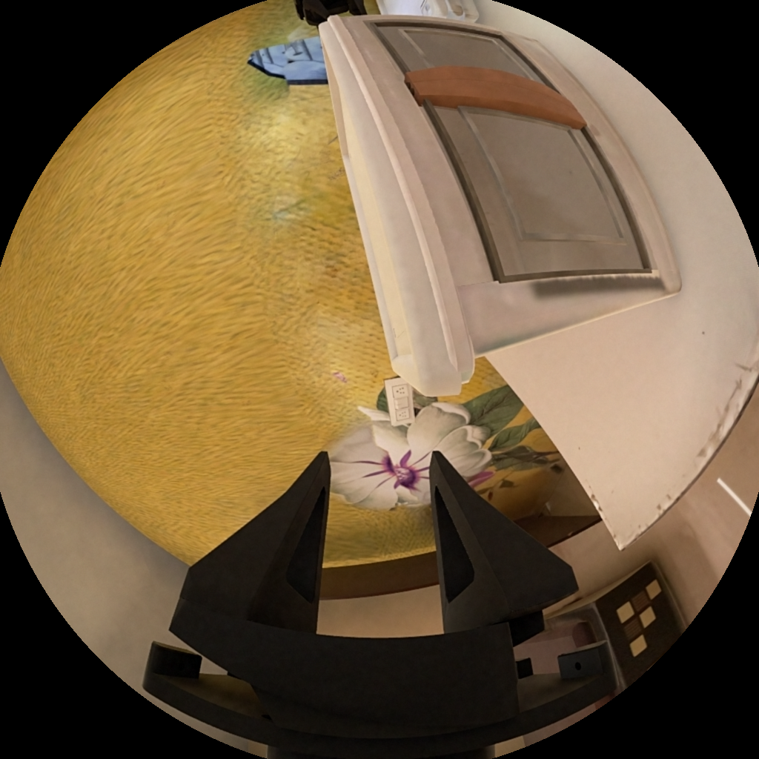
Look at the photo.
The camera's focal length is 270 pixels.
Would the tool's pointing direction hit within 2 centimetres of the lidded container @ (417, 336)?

No

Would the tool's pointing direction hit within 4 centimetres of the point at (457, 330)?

No

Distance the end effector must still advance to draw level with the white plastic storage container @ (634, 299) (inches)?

2.8 inches from the fingertips.

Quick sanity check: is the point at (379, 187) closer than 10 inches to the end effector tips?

Yes

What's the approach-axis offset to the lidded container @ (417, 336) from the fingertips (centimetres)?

5.1 centimetres from the fingertips.

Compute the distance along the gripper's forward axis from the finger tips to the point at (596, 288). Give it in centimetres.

Around 6.7 centimetres forward.

